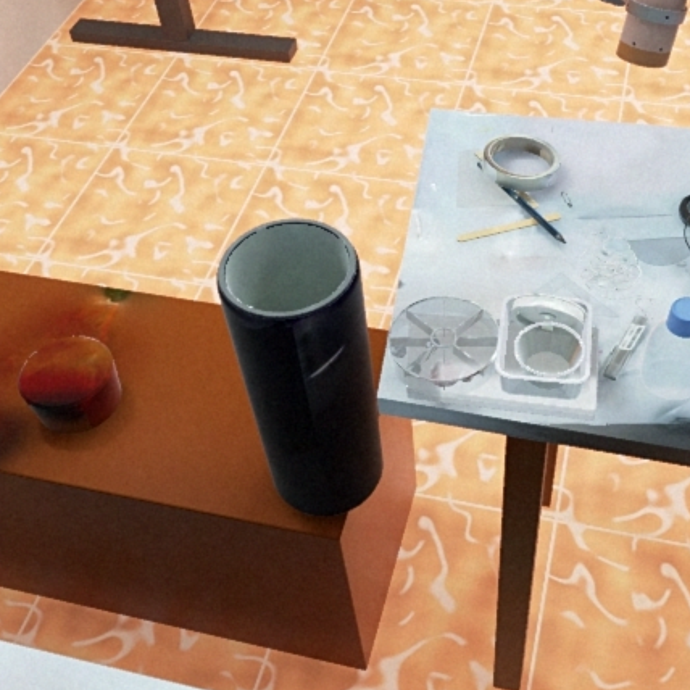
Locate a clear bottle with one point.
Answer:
(668, 369)

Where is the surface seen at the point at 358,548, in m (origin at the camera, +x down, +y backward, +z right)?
(0.269, -1.255, 0.019)

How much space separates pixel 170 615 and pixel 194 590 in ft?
0.433

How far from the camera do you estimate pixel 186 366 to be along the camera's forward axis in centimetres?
133.6

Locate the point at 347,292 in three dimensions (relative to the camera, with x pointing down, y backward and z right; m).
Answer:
(-0.050, -0.900, 0.003)

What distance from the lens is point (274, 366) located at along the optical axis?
936 millimetres

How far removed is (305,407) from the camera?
0.983m

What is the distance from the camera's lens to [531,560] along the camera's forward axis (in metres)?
1.088

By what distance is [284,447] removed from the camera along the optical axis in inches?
41.42

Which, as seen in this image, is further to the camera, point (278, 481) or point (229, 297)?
point (278, 481)

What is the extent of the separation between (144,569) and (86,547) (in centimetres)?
8.7

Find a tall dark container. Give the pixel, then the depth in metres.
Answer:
(307, 278), 1.023 metres

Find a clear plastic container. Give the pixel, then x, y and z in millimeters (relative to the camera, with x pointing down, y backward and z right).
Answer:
(487, 394), at (43, -824, 125)

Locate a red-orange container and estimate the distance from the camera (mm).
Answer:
(57, 392), 1243 mm

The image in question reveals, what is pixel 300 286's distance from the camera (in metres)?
1.034

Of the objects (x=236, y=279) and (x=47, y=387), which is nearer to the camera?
(x=236, y=279)

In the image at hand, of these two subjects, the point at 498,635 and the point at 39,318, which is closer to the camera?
the point at 498,635

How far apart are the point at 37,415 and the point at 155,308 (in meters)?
0.242

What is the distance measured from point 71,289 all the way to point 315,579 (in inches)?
22.90

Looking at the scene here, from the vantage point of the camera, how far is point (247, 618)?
141.2cm

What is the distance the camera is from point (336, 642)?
1.391 m
